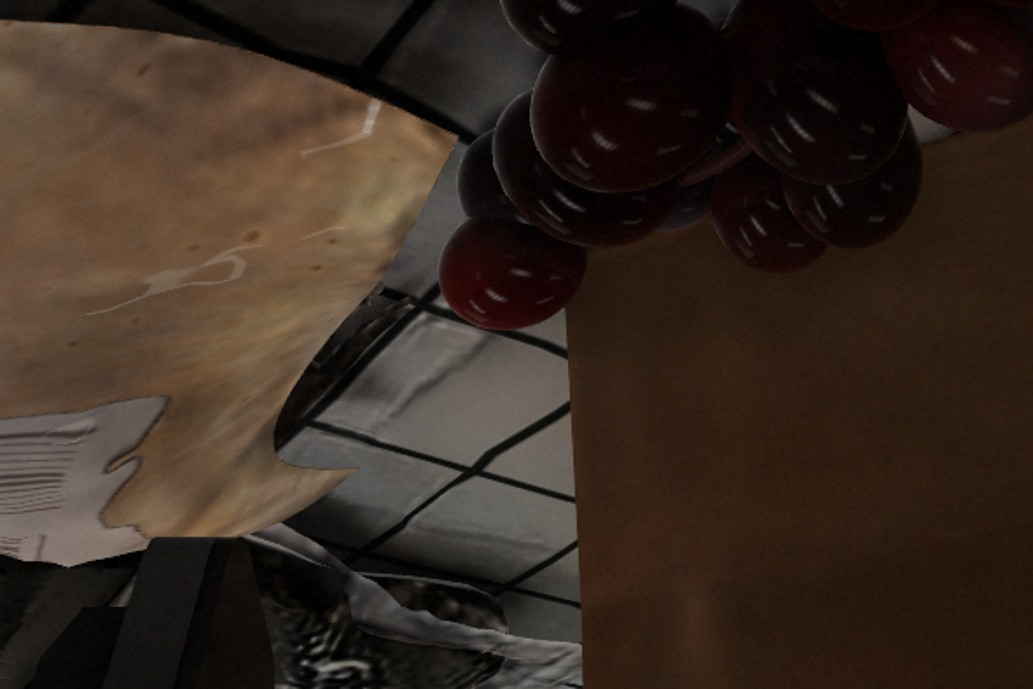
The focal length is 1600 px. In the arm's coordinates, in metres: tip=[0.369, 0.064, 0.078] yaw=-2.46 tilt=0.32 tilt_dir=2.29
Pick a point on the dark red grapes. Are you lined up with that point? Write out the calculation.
Dark red grapes: pixel (670, 76)
Where the gripper would land: above the picture
Error right in the picture ≈ 0.000 m
Error up in the picture ≈ -0.010 m
Picture right, in the arm's axes = (cos(yaw), sin(yaw)) = (cos(-2.46), sin(-2.46)) = (-0.777, -0.630)
Picture up, in the arm's axes = (-sin(yaw), cos(yaw)) = (0.630, -0.777)
Move = error right × picture right + error up × picture up = 0.000 × (-0.777, -0.630) + (-0.010) × (0.630, -0.777) = (-0.006, 0.008) m
New position = tip + move = (0.369, 0.064) + (-0.006, 0.008) = (0.363, 0.072) m
Length of the move = √((-0.006)² + 0.008²) = 0.010 m
Lined up (within 0.02 m)? 0.010 < 0.02, so yes
